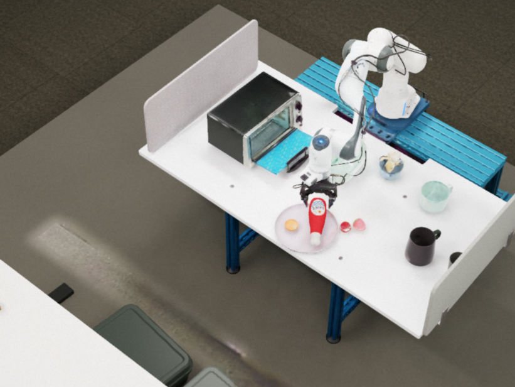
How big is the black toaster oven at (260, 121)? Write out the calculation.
Physical size ≈ 42.3 cm
Edge pixels: (225, 99), (305, 150)
Apparent size = sqrt((305 - 225)^2 + (150 - 99)^2) = 95 px
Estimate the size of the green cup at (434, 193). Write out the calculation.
Physical size ≈ 14.3 cm
Edge pixels: (430, 212), (438, 181)
Apparent size = sqrt((438 - 430)^2 + (212 - 181)^2) = 32 px
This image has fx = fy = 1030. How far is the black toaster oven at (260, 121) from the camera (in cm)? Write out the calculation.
Distance from the camera = focal length * physical size / apparent size = 1030 * 42.3 / 95 = 458.6 cm
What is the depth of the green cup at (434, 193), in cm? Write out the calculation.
Distance from the camera = focal length * physical size / apparent size = 1030 * 14.3 / 32 = 460.3 cm
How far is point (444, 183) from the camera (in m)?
4.549
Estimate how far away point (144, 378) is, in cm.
362.4
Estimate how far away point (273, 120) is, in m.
4.717
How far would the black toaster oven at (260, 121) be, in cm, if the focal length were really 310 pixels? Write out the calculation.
Distance from the camera = focal length * physical size / apparent size = 310 * 42.3 / 95 = 138.0 cm
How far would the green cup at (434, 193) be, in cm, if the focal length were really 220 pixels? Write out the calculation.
Distance from the camera = focal length * physical size / apparent size = 220 * 14.3 / 32 = 98.3 cm
